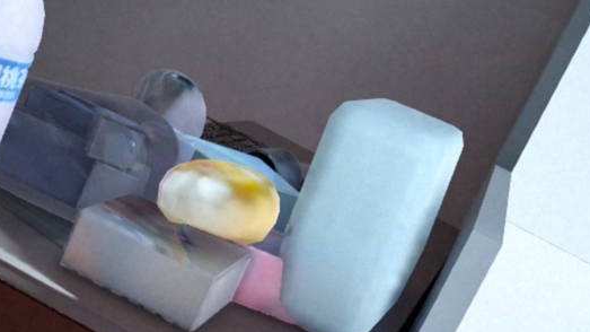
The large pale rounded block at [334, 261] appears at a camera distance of 0.840 m.
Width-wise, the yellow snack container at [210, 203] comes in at 0.059 m.
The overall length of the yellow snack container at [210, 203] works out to 0.094 m.
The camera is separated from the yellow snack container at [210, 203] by 0.708 m.
